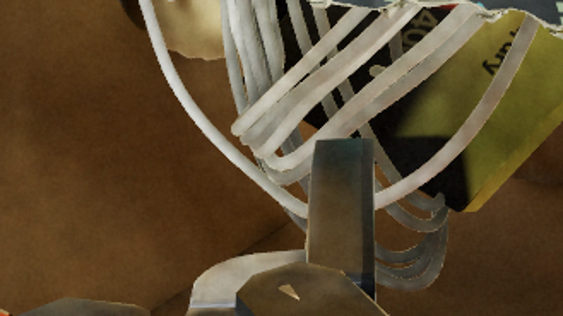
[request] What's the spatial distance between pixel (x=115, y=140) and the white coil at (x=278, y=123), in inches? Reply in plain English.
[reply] distance from pixel (x=115, y=140) to the white coil at (x=278, y=123) is roughly 5.7 in
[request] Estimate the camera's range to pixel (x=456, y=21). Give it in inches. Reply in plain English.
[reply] The distance from the camera to pixel (x=456, y=21) is 9.7 in.
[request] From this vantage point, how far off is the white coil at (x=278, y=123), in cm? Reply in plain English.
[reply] The distance from the camera to the white coil at (x=278, y=123) is 30.1 cm.
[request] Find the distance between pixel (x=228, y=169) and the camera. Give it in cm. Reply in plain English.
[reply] Along the camera's viewing axis, pixel (x=228, y=169) is 47.1 cm out.
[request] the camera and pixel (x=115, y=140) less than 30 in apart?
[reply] Yes
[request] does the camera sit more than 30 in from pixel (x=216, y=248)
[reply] No
